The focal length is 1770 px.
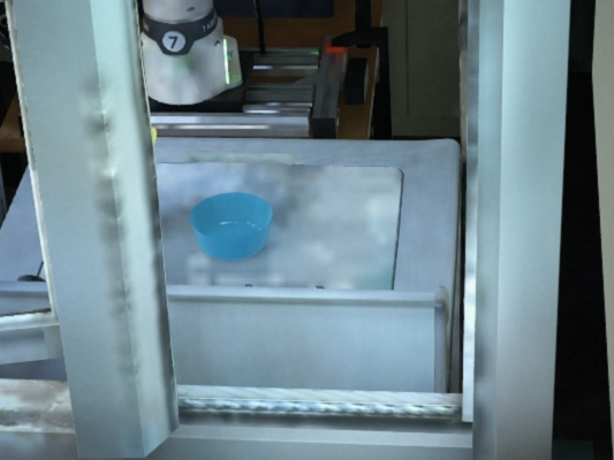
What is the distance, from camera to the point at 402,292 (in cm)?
216.6

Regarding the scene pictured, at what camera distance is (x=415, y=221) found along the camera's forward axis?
8.588ft

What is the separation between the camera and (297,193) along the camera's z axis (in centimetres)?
267.9

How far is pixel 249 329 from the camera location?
219.0cm

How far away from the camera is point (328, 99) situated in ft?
9.490

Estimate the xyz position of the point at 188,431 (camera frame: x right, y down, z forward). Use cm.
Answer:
(-13.2, 22.5, 197.0)

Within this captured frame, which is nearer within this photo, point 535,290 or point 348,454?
point 535,290

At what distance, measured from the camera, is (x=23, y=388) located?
6.720 ft

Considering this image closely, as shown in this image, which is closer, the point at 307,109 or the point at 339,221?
the point at 339,221

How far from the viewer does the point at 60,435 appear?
1982 millimetres

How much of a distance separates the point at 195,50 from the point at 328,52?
0.280m

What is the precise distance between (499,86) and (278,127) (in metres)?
1.201

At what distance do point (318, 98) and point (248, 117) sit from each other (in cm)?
12.3

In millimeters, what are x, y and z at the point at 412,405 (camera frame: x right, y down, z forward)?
(117, 195, 1967)

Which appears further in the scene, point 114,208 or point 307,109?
point 307,109

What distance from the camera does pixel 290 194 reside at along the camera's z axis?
267.7cm

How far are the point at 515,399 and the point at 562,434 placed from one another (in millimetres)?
1761

